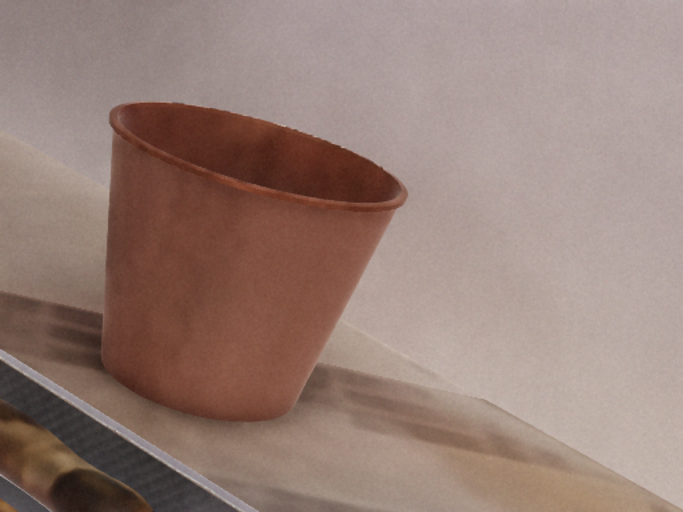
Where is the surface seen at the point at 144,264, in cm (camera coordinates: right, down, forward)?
(-7.6, 0.3, 50.7)

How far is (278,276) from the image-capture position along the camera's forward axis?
1.634 ft

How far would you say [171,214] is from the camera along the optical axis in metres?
0.492

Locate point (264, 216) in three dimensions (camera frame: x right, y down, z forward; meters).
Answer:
(-0.028, -0.015, 0.484)

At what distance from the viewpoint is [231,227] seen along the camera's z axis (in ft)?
1.595

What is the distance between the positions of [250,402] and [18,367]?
11.4 centimetres

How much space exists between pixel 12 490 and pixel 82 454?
0.98 inches

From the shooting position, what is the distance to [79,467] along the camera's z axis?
414 mm

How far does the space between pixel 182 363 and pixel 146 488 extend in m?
0.099

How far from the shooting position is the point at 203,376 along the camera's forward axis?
51.6 cm

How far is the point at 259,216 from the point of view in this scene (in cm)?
48.4

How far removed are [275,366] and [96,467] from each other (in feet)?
0.357

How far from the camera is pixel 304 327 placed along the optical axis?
51.9 centimetres

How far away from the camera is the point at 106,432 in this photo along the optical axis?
16.85 inches

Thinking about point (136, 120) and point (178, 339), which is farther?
point (136, 120)

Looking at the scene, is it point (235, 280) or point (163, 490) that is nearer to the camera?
point (163, 490)

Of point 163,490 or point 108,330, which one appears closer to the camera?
point 163,490
